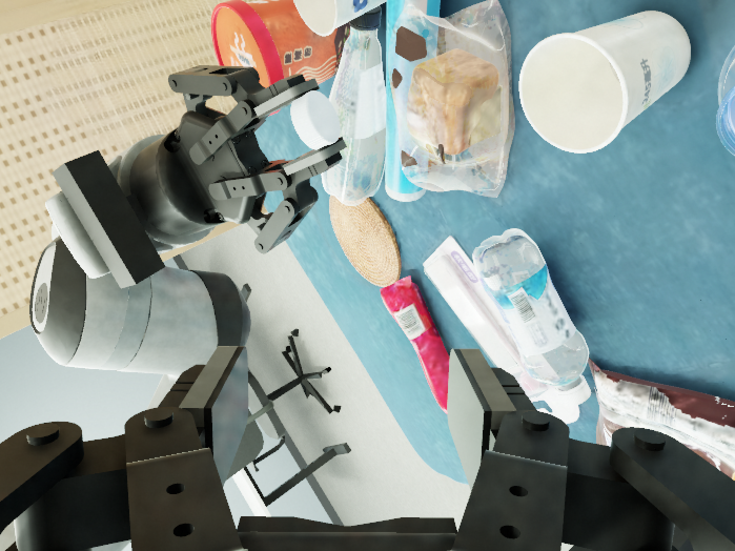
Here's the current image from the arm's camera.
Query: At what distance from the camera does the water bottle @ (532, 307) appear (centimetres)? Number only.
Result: 53.1
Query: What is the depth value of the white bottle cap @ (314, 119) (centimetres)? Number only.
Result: 31.7
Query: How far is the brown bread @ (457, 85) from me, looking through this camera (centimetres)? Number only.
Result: 45.6
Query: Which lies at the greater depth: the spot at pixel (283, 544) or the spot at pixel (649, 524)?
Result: spot at pixel (649, 524)
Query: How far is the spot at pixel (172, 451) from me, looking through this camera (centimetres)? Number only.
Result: 9.9
